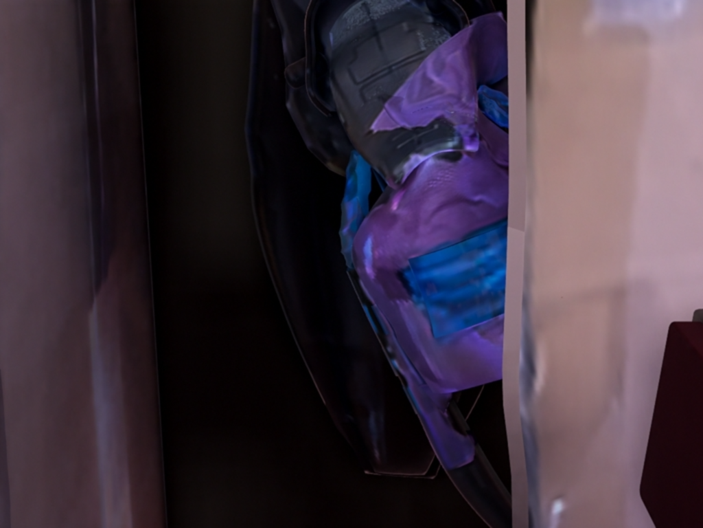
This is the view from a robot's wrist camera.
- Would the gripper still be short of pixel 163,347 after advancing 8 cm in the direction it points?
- Yes.
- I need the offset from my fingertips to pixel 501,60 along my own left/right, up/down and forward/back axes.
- Right by 5.0 cm / up by 1.8 cm / forward by 12.6 cm.
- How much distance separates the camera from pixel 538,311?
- About 10.1 cm.
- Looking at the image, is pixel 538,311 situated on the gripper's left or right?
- Right.
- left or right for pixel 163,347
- Left.
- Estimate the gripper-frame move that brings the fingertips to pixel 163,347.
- Left by 5.0 cm / down by 7.9 cm / forward by 15.4 cm.
